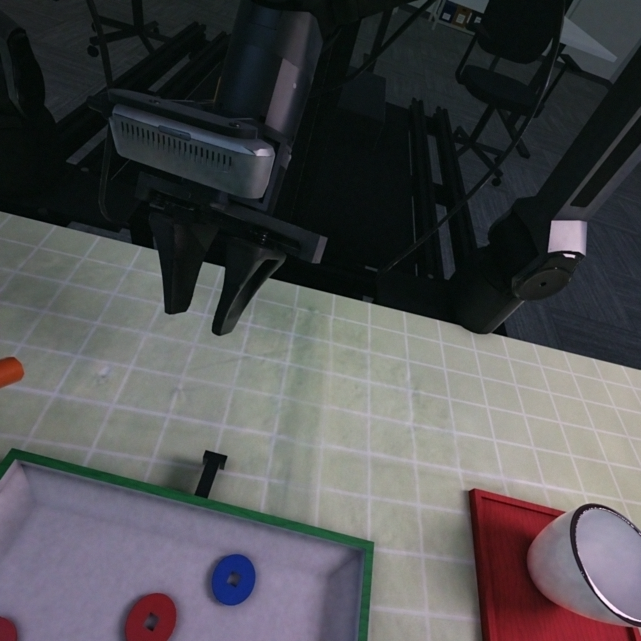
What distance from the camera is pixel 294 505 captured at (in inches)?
12.48

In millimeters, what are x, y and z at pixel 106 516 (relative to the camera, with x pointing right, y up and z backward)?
(-153, -140, -274)

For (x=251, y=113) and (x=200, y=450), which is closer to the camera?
(x=251, y=113)

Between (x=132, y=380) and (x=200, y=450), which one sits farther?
(x=132, y=380)

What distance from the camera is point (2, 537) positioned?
250 mm

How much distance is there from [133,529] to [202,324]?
0.19m

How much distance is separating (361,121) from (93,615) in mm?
836

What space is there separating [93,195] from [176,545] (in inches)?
16.57

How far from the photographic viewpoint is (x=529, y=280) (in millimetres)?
405

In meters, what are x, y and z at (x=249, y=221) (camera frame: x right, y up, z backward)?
(-0.046, 0.063, -0.245)

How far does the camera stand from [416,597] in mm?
300

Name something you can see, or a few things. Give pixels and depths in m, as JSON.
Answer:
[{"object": "blue coin", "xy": [241, 594], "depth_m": 0.263}, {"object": "white cup", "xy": [587, 569], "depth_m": 0.324}, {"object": "red coin", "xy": [165, 611], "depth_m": 0.248}]

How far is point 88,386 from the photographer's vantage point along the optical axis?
0.34m

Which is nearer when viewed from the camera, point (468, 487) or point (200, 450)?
point (200, 450)

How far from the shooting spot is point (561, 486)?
0.40 metres

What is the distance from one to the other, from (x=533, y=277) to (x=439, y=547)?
27.9 centimetres

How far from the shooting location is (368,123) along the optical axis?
2.574 ft

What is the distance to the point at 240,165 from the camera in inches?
6.89
